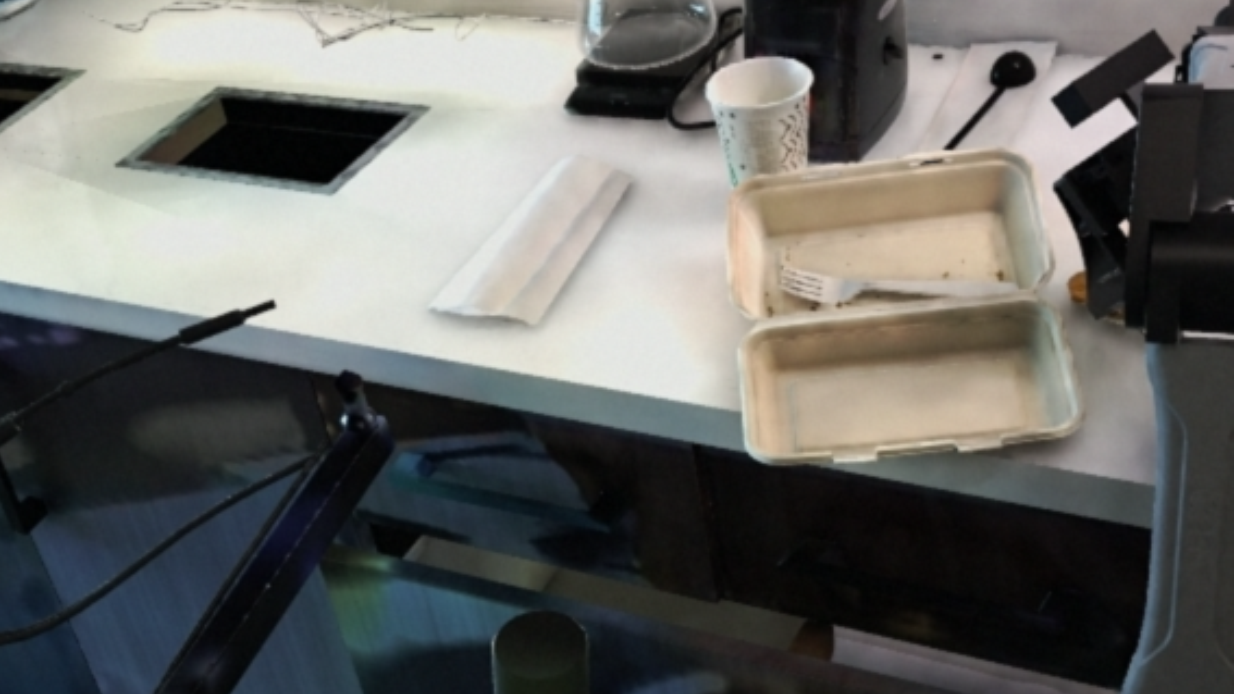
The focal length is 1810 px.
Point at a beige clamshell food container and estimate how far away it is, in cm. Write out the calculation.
Pixel: (812, 405)
Edge pixels: (756, 321), (1035, 292)
Apparent span = √((1035 - 756)² + (321 - 292)²) = 281 px
True span ≈ 20.3 cm
Depth = focal length × true span / apparent span = 1810 × 20.3 / 281 = 130.8 cm
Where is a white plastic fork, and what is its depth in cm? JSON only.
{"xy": [828, 292], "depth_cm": 140.7}
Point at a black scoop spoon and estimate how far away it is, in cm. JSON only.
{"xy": [1004, 66], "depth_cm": 164.2}
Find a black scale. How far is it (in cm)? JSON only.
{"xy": [630, 94], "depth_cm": 173.9}
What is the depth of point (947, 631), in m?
1.378
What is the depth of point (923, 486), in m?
1.300
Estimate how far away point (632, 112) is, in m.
1.725
